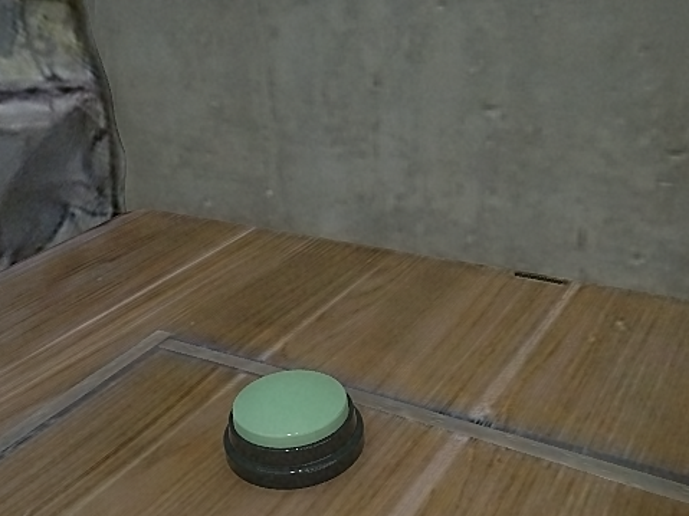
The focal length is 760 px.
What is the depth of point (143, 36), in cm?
79.1
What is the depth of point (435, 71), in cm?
64.2
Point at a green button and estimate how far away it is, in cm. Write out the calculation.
Pixel: (269, 424)
Endpoints: (222, 439), (362, 419)
Apparent size = √((362 - 222)² + (439 - 419)²) = 141 px
Physical size ≈ 8.6 cm
Depth = focal length · physical size / apparent size = 760 · 8.6 / 141 = 46.4 cm
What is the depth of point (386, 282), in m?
0.671
